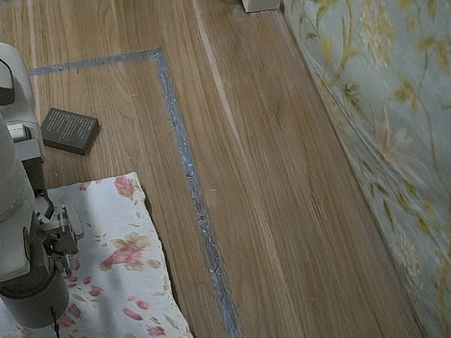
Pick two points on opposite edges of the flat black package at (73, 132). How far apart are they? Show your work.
True size ≈ 9.6 cm
Endpoints: (41, 124), (93, 137)
Apparent size = √((93 − 41)² + (137 − 124)²) = 54 px
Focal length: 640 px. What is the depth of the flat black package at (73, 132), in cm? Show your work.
Depth = focal length × true size / apparent size = 640 × 9.6 / 54 = 113.8 cm
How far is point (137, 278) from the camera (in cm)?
94.4
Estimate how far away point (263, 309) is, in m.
0.944
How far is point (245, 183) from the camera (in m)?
1.076
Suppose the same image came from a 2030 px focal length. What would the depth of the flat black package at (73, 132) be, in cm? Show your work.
Depth = focal length × true size / apparent size = 2030 × 9.6 / 54 = 360.9 cm
